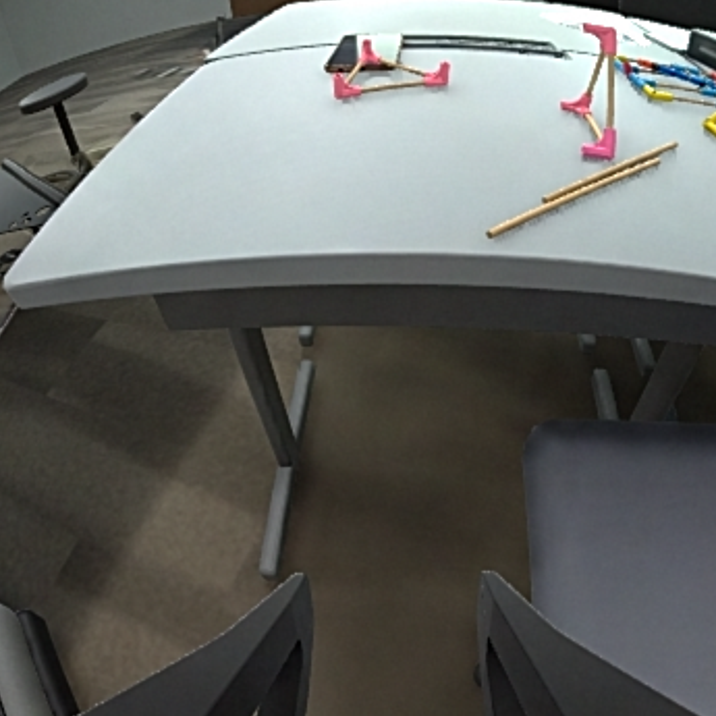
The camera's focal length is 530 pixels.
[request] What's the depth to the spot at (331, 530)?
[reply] Roughly 32.6 inches.
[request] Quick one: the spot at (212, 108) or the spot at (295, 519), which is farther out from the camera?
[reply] That's the spot at (295, 519).
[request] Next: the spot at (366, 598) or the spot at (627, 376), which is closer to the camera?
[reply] The spot at (366, 598), it seems.
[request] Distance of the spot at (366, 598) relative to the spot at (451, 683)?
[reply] It's about 7.2 inches.
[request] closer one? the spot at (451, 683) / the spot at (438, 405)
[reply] The spot at (451, 683).
